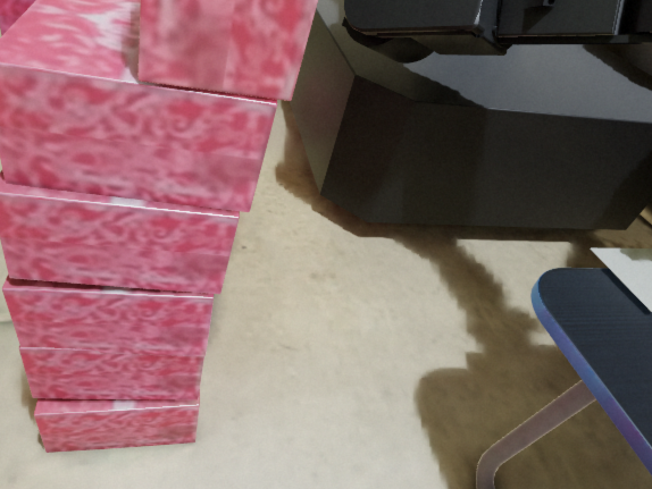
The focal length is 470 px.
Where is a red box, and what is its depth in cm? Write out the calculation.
Position in the image: (149, 378)
Edge pixels: (25, 371), (200, 382)
Size in pixels = √((200 − 25)² + (382 − 371)²) = 175 px
True size ≈ 14.0 cm
Distance = focal length × true size / size in pixels = 470 × 14.0 / 175 = 37.6 cm
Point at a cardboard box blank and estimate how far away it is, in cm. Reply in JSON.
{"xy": [642, 272], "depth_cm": 40.9}
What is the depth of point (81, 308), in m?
0.33
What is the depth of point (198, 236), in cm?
29.5
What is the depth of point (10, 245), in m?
0.29
